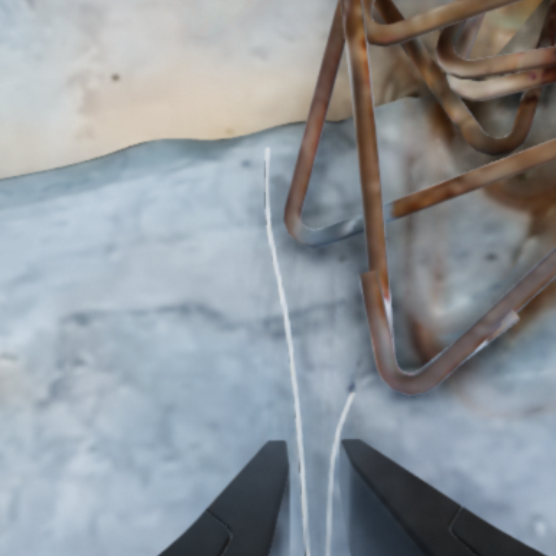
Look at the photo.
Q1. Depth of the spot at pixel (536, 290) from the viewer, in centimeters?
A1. 13.5 centimeters

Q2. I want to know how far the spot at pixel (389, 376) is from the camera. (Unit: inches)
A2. 5.6 inches

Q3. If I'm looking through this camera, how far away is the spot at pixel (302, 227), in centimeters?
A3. 15.7 centimeters

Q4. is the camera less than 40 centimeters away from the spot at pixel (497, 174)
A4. yes

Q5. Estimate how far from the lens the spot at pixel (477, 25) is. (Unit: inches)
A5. 6.5 inches

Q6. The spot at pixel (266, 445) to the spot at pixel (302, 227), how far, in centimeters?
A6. 7.3 centimeters

